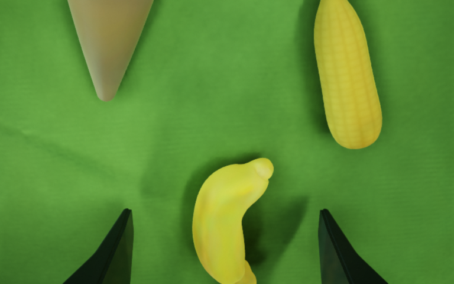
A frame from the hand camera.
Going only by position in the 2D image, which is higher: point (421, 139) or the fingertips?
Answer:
point (421, 139)
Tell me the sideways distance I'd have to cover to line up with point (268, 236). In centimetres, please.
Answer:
right: 1.8 cm
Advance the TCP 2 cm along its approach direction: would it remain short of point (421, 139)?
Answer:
no
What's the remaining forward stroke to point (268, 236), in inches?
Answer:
about 0.5 in
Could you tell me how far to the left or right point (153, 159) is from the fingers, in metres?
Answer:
left: 0.028 m
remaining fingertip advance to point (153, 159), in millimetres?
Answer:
about 7 mm
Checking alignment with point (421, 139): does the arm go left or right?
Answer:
right
